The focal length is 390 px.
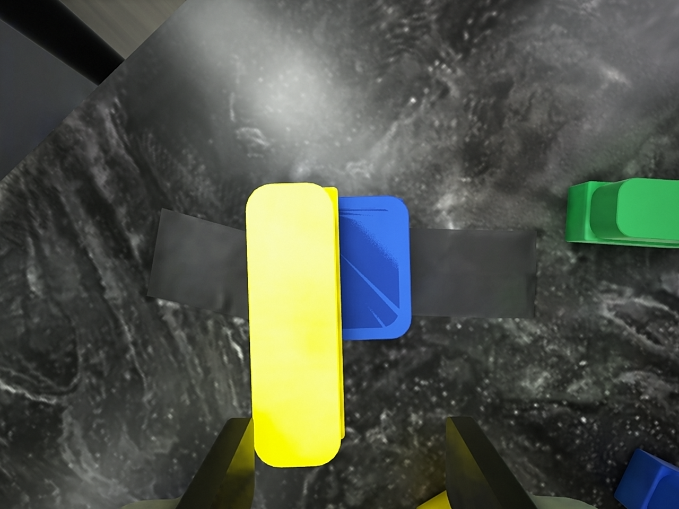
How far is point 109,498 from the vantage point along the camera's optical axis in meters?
0.221

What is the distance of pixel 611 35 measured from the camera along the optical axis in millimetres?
221

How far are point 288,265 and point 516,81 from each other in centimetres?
18.3

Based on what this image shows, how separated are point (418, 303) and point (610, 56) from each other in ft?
0.586

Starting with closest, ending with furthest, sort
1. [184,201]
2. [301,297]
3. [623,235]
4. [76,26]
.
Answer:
[301,297], [623,235], [184,201], [76,26]

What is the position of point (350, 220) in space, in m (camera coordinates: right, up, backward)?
(0.005, 0.014, -0.162)

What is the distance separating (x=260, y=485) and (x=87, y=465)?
0.099 m

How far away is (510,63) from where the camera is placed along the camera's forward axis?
0.724 feet

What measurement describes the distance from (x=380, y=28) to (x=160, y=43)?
0.124 m

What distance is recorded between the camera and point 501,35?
221mm

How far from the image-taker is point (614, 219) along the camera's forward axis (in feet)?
0.608

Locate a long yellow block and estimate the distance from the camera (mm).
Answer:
[287, 359], 125 mm

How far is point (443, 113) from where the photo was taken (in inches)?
8.69

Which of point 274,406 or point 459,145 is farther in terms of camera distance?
point 459,145

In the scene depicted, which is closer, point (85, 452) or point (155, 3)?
point (85, 452)

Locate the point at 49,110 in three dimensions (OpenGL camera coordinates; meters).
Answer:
(-0.286, 0.142, -0.382)

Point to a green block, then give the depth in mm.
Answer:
(626, 204), 184 mm

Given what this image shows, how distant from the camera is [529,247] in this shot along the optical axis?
0.728ft

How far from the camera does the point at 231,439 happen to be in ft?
0.277
